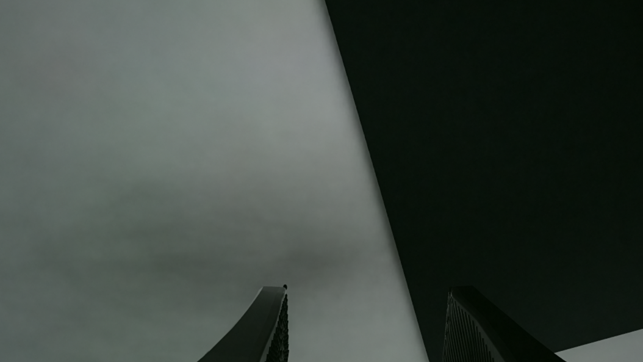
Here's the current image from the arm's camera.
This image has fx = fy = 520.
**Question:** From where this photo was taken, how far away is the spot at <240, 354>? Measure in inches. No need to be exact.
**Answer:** 4 inches

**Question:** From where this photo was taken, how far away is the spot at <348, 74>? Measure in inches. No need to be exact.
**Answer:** 5 inches

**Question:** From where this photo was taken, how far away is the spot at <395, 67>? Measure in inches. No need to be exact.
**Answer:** 5 inches

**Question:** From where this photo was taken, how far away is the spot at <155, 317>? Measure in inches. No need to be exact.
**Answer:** 7 inches

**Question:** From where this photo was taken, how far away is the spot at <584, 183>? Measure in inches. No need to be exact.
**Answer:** 6 inches

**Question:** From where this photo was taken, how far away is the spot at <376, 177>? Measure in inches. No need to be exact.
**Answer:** 6 inches

